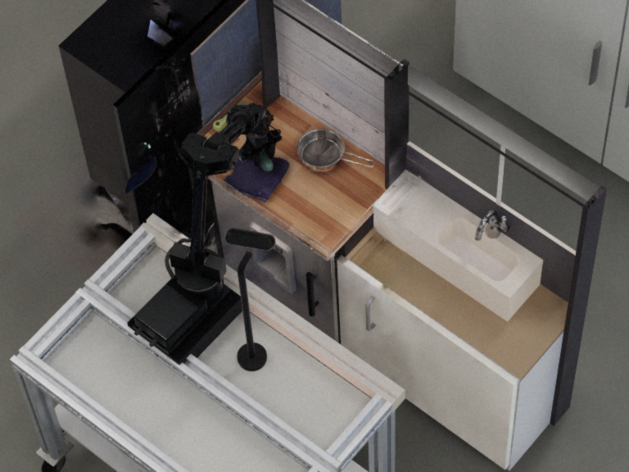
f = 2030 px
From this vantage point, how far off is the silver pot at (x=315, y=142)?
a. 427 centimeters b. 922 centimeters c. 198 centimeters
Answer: a. 427 centimeters
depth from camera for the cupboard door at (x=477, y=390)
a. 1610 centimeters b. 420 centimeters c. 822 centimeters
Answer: b. 420 centimeters
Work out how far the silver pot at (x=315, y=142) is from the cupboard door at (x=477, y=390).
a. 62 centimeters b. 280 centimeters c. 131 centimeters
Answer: a. 62 centimeters
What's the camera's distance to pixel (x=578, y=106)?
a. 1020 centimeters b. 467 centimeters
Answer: b. 467 centimeters
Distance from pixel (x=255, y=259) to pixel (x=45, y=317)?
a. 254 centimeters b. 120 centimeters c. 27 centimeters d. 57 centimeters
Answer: d. 57 centimeters
